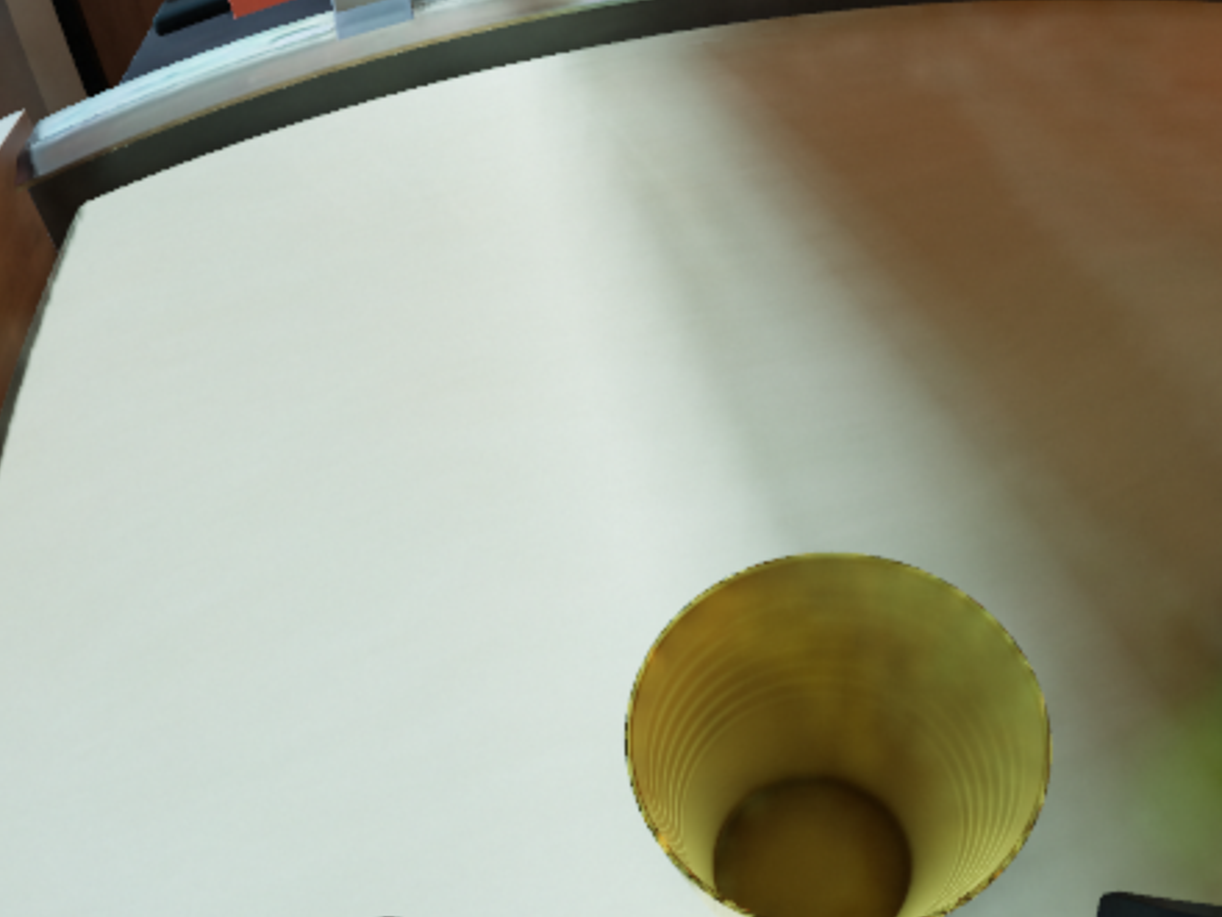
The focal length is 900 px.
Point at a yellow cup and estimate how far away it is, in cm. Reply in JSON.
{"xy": [926, 779], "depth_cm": 20.9}
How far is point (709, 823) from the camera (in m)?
0.217
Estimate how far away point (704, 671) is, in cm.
18.6
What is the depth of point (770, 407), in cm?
33.0
